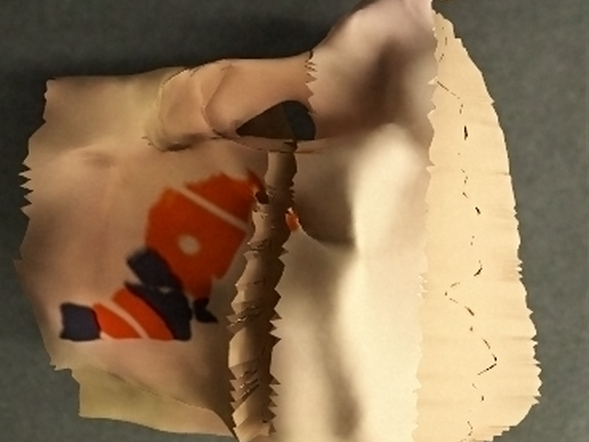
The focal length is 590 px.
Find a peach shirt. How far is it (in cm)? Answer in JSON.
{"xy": [371, 388], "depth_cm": 19.4}
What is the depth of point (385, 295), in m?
0.209
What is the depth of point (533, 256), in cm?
36.0
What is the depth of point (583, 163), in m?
0.348
